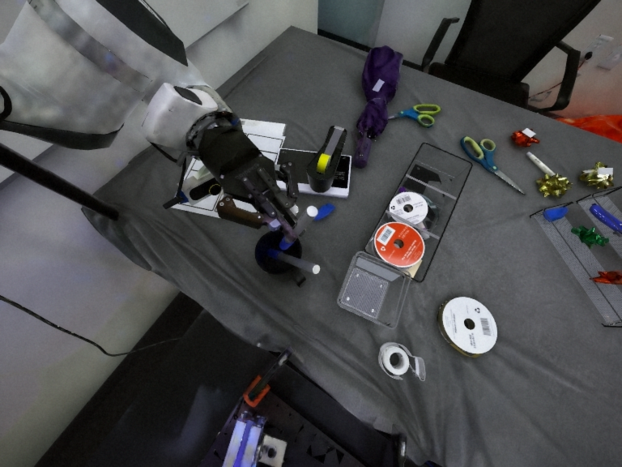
Relative to the camera, the purple umbrella at <377, 82> sits at a depth of 619 millimeters.
Between the empty clear container at <373, 282> and the scissors at <415, 117>, the more distant from the lens is the scissors.
Along the camera's viewing axis, the marker at <309, 212> is 228 millimeters out.
Of the clear tape at <390, 346> and the black tape dispenser at <318, 186>, the one nearer the lens is the clear tape.
